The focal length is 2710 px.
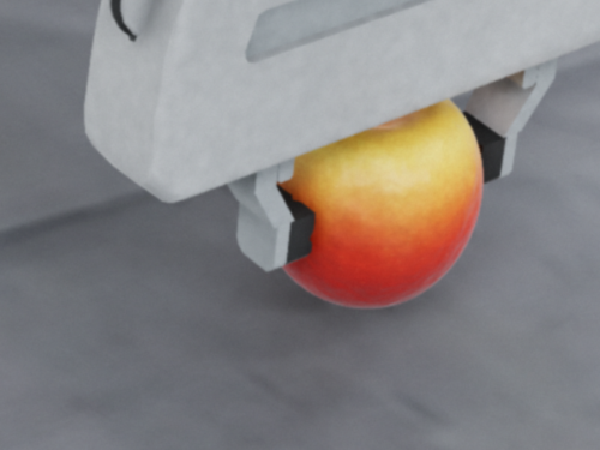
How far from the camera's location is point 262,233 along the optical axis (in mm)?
787

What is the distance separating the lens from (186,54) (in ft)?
2.313

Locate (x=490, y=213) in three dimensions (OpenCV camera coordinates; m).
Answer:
(0.063, -0.004, 0.897)

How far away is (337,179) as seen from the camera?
2.580 feet

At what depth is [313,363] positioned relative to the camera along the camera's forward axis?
0.825 metres

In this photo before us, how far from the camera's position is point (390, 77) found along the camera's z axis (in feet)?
2.503

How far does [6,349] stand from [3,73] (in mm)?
156

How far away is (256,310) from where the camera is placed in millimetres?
844

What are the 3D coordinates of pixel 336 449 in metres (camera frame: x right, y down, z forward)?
(0.011, 0.066, 0.792)

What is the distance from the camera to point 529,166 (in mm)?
921

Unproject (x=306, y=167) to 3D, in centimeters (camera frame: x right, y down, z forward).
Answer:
(0.2, -1.7, 79.1)

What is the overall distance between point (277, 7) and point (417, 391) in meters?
0.150

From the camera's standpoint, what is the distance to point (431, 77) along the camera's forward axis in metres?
0.774

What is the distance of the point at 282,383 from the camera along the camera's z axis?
0.816m
